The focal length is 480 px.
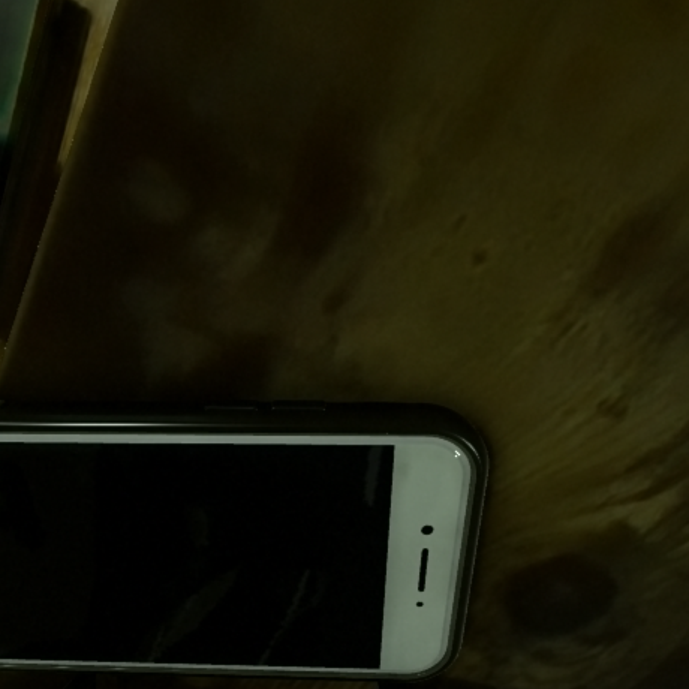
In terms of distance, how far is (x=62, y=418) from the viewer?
0.084 metres

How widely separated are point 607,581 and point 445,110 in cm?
10.8

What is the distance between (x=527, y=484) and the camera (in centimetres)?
10.5

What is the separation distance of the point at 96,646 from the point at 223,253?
0.313ft

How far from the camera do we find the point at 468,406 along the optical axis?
0.319ft

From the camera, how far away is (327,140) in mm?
78

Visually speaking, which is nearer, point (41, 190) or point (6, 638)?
point (6, 638)

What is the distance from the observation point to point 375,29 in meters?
0.074

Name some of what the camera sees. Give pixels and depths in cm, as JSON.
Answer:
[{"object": "white smartphone", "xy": [340, 548], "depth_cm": 9.7}]

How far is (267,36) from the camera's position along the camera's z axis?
7.3cm

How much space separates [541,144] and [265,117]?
4.4 centimetres

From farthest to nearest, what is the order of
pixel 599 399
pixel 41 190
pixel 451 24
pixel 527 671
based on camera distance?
pixel 41 190
pixel 527 671
pixel 599 399
pixel 451 24

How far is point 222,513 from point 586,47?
10.0 cm

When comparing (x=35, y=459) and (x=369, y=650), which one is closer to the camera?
(x=35, y=459)

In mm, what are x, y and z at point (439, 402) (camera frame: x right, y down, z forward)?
(18, 12, 97)

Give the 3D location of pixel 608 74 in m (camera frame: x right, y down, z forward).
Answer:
(0.040, -0.041, 0.078)

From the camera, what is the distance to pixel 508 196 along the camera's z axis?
0.274 feet

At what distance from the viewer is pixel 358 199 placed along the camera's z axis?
0.082 m
